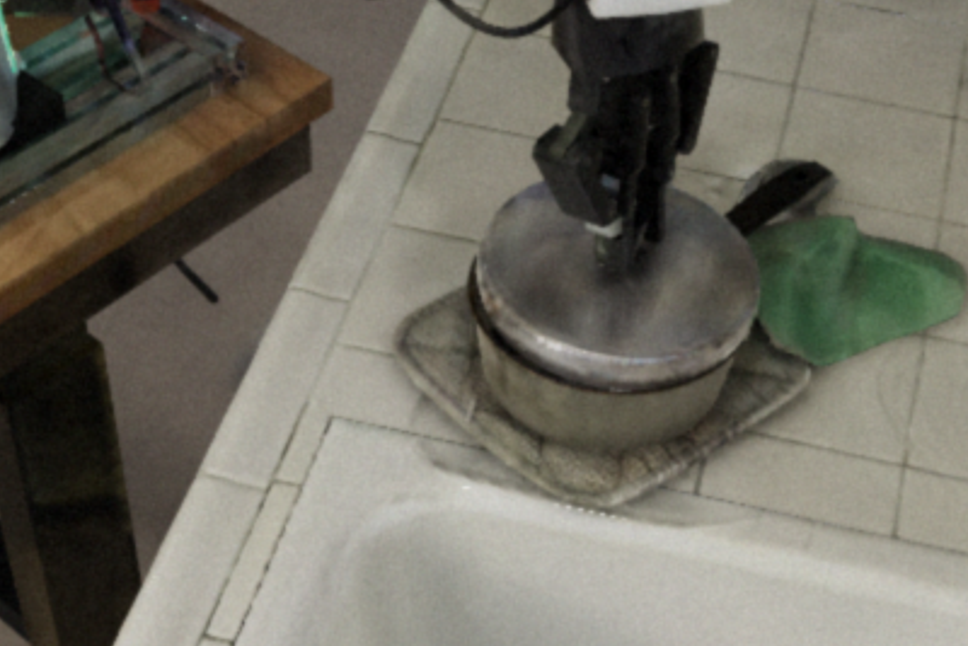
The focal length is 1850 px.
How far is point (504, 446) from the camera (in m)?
1.016
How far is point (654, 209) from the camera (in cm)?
98.4
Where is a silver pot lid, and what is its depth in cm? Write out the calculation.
Location: (664, 318)
Edges: (477, 278), (759, 294)
Span in the image = sqrt((759 - 477)^2 + (294 - 278)^2) = 282 px
Real span ≈ 15.3 cm
Distance from the camera = focal length * real span / span in the image = 1850 * 15.3 / 282 = 100.4 cm
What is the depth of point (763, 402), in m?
1.054
